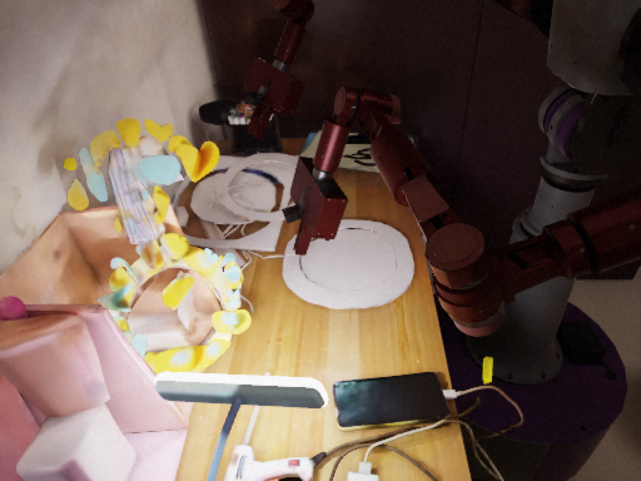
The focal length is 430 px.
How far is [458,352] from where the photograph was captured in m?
1.224

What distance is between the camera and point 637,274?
185.6 centimetres

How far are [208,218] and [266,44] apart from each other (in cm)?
62.2

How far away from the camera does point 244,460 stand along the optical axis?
1.854ft

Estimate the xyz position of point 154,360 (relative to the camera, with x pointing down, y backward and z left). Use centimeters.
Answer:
(17.8, -64.6, 24.6)

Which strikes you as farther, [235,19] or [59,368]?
[235,19]

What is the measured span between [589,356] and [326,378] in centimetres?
86.2

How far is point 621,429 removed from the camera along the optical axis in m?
1.344

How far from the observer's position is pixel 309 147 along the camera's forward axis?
129.4 cm

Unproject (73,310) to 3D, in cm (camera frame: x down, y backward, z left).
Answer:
(7.7, -48.2, 27.4)

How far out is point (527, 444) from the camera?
102.1cm

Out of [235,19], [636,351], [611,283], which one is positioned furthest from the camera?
[611,283]

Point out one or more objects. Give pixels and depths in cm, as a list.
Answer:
- black phone (366,402): 63.6 cm
- white disc (329,296): 81.4 cm

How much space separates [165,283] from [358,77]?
36.48 inches

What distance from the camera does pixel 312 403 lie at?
40.9 cm

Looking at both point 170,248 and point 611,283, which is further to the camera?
point 611,283

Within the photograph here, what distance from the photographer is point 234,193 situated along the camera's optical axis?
42.88 inches

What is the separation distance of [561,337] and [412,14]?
3.304ft
